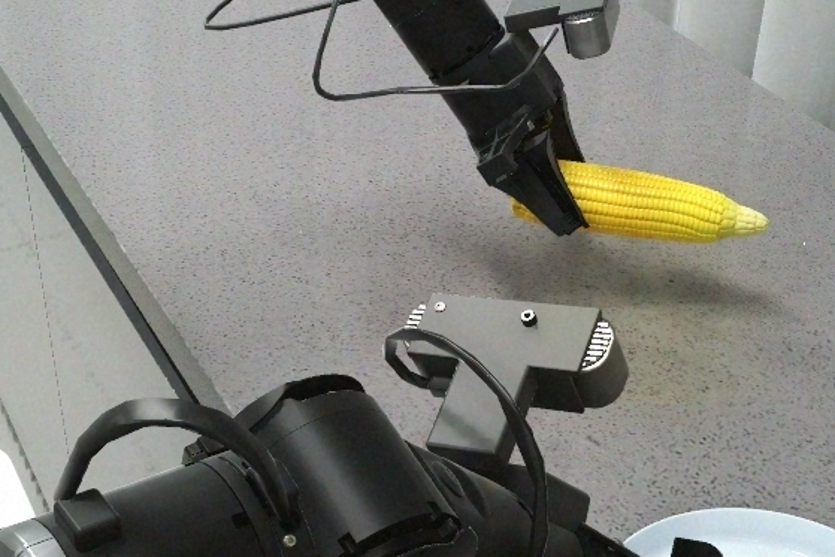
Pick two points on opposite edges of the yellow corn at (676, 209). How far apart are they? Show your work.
Actual size ≈ 12.7 cm
Edge pixels: (573, 195), (769, 223)
Size in pixels = √((769 − 573)² + (223 − 195)²) = 198 px
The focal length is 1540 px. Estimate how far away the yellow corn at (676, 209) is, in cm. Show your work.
Distance from the camera = focal length × actual size ÷ size in pixels = 1540 × 12.7 ÷ 198 = 98.8 cm
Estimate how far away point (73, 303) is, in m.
1.472
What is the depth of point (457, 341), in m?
0.552
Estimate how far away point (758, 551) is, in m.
0.838
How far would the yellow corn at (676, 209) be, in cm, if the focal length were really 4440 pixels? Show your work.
Distance from the camera = focal length × actual size ÷ size in pixels = 4440 × 12.7 ÷ 198 = 284.8 cm
